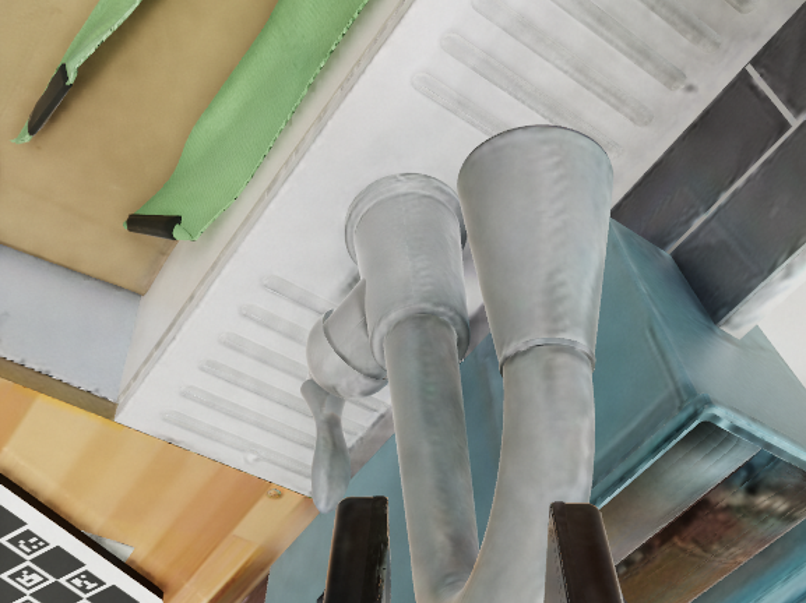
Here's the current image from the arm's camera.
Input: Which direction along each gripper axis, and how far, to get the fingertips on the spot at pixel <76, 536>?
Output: Left: 18.9 cm, then down: 19.9 cm, then forward: 27.7 cm
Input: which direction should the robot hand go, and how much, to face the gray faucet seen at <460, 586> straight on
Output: Left: 0.0 cm, then down: 6.1 cm
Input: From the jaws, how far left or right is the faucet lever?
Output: Left: 4.2 cm
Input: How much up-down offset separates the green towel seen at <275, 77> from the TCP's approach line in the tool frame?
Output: Up: 2.3 cm
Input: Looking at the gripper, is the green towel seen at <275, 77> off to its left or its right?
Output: Left
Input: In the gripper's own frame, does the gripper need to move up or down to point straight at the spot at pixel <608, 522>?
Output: Down
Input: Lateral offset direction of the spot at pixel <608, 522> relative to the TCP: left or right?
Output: Right
